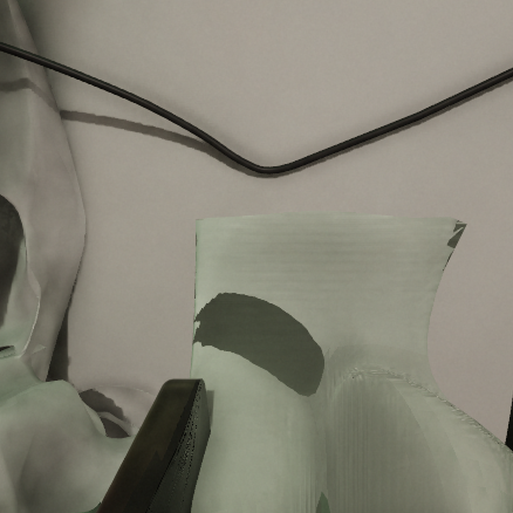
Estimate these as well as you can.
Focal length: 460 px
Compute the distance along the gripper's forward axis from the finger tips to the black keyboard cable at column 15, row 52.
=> 12.8cm from the fingertips.
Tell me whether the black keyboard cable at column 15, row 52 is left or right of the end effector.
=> I'm going with left.
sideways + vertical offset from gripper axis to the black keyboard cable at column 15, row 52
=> Go 13.4cm left and 7.1cm up.
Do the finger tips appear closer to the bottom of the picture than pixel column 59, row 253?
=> Yes.
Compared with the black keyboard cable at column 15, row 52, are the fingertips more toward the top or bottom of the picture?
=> The fingertips are closer to the bottom edge than the black keyboard cable at column 15, row 52.
